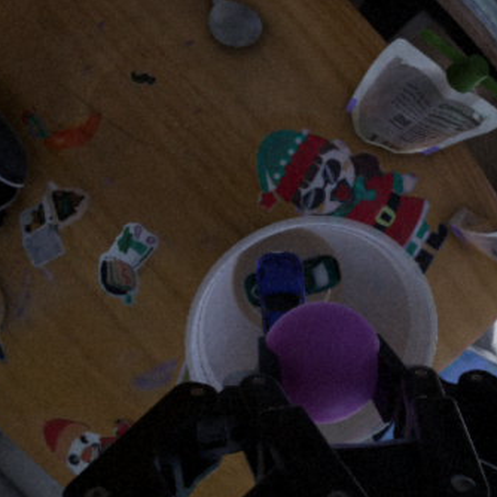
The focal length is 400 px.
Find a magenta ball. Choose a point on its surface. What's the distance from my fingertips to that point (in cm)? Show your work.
Where the fingertips would meet: at (317, 355), depth ≈ 16.8 cm
Magenta ball: at (326, 347), depth ≈ 13.7 cm
Forward = object depth − fingertip depth = 13.7 − 16.8 = -3.1 cm
Right of the fingertips ≈ -0.1 cm
Down from the fingertips ≈ -0.8 cm
Straight-line distance = √(forward² + right² + down²) = √((-3.1)² + (-0.1)² + (-0.8)²) = 3.2 cm
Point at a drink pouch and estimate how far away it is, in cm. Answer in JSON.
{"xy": [393, 104], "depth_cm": 22.4}
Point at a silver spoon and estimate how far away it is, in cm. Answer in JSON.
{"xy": [243, 23], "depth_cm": 25.9}
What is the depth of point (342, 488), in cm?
6.8
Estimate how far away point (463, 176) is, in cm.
30.1
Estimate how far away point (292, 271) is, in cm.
26.1
